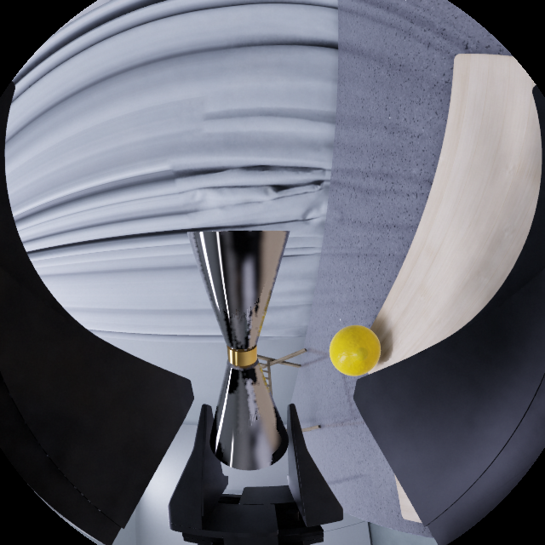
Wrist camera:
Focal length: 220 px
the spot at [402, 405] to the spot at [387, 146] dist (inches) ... 11.5
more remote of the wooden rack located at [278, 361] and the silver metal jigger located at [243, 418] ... wooden rack
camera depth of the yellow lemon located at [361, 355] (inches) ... 8.5
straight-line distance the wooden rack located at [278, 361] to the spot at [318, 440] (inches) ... 13.9
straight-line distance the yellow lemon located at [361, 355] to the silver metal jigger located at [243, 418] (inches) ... 6.8
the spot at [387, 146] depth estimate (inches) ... 9.1
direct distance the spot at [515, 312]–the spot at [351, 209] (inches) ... 15.2
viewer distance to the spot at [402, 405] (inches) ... 2.0
